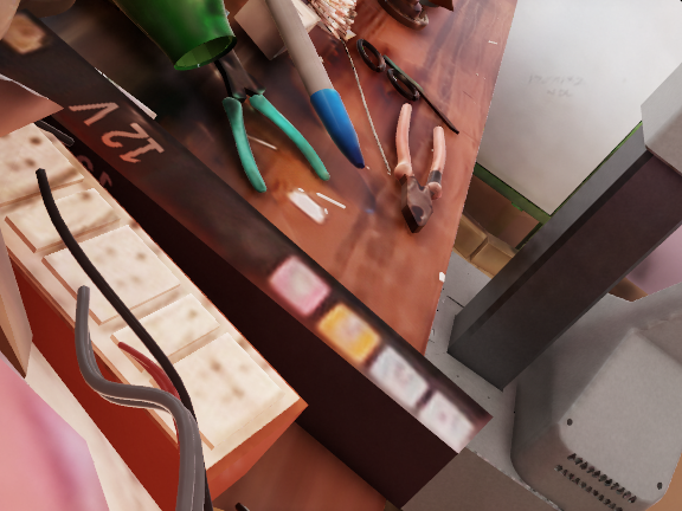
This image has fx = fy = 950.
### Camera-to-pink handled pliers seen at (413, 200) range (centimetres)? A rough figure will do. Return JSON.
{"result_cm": 79}

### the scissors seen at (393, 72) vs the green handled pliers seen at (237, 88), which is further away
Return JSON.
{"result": "scissors"}

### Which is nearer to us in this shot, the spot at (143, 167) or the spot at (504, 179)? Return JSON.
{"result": "spot at (143, 167)"}

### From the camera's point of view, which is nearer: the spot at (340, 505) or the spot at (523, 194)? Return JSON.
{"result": "spot at (340, 505)"}

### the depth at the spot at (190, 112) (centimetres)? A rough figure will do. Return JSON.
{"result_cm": 71}

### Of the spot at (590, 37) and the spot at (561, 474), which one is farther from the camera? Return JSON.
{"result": "spot at (590, 37)"}

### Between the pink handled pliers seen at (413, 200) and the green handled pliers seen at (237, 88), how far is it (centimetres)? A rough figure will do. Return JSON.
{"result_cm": 17}

